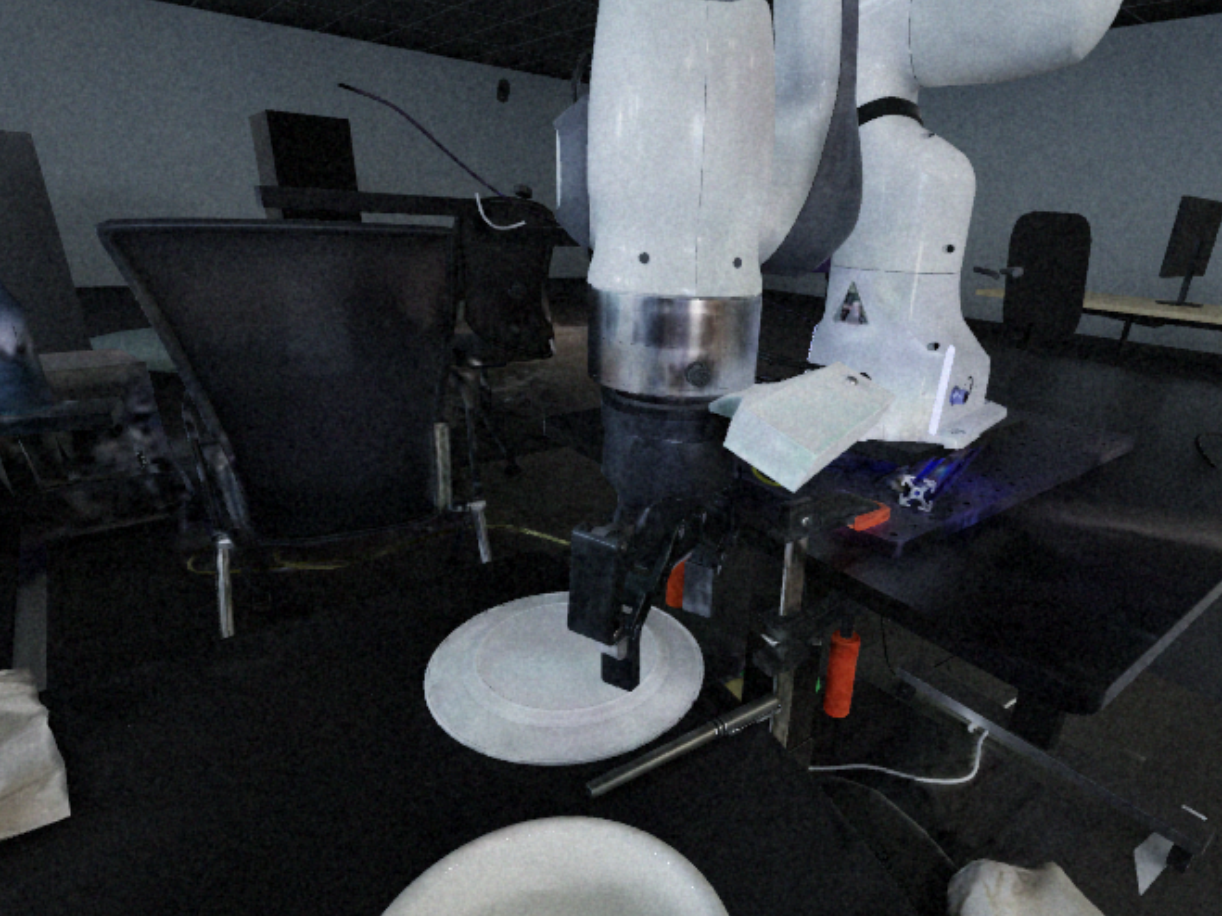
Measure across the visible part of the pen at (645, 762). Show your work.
Actual size ~ 8.5 cm
Edges: (586, 793), (713, 729)
Size in pixels = sqrt((713 - 586)**2 + (793 - 729)**2) = 142 px
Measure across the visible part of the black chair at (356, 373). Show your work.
Actual size ~ 50.9 cm
Edges: (183, 423), (454, 345)
Size in pixels = sqrt((454 - 183)**2 + (423 - 345)**2) = 282 px
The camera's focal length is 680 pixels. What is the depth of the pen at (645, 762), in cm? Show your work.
Depth = focal length * actual size / size in pixels = 680 * 8.5 / 142 = 40.7 cm
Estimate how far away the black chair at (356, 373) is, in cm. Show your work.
Depth = focal length * actual size / size in pixels = 680 * 50.9 / 282 = 122.7 cm
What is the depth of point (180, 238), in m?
1.053
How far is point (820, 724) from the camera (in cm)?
149.0
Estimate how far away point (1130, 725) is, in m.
1.535
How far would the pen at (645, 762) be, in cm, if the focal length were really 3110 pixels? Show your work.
Depth = focal length * actual size / size in pixels = 3110 * 8.5 / 142 = 186.2 cm
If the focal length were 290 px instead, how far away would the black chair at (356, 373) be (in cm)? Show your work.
Depth = focal length * actual size / size in pixels = 290 * 50.9 / 282 = 52.3 cm
